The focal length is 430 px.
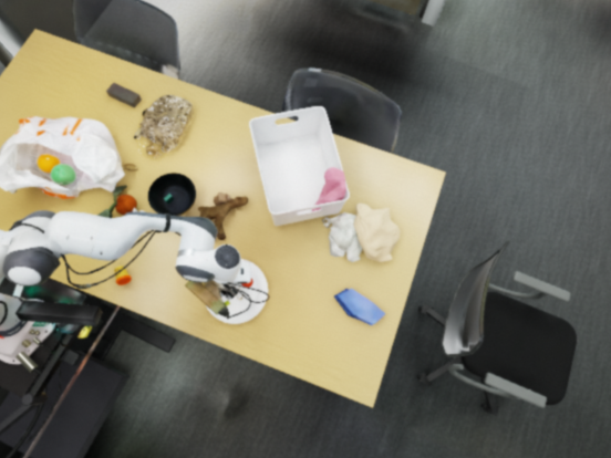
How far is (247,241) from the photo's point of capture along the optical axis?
1.565 meters

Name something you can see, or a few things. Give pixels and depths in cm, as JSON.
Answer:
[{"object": "crumpled grey cloth", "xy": [340, 240], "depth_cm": 152.5}, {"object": "black bowl", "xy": [172, 186], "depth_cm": 161.4}, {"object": "beige cloth", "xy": [376, 235], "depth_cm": 150.5}, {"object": "white plastic bin", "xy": [289, 165], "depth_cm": 166.7}, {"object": "white plastic bag", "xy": [78, 135], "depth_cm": 154.3}, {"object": "chair", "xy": [503, 324], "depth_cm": 182.9}]

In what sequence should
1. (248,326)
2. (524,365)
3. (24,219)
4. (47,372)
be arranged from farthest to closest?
(524,365) → (248,326) → (24,219) → (47,372)

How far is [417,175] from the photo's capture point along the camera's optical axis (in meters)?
1.668

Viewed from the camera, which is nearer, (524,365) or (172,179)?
(172,179)

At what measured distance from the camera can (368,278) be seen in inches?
60.31

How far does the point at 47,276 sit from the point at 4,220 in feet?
2.311

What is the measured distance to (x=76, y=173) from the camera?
1630 millimetres

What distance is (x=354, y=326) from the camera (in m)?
1.476

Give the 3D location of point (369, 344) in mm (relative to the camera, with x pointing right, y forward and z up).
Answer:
(218, 1458, -396)

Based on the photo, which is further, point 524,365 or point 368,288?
point 524,365

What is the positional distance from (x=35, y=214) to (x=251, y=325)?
725 mm

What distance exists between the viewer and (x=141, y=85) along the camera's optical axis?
176.7 cm

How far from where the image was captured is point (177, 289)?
59.18 inches

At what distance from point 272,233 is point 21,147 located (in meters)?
1.002

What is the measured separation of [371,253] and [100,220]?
86.4 centimetres

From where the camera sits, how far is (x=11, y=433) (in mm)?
1954

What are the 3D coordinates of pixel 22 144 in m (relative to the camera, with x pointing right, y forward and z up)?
(-1.062, 1.623, 0.318)
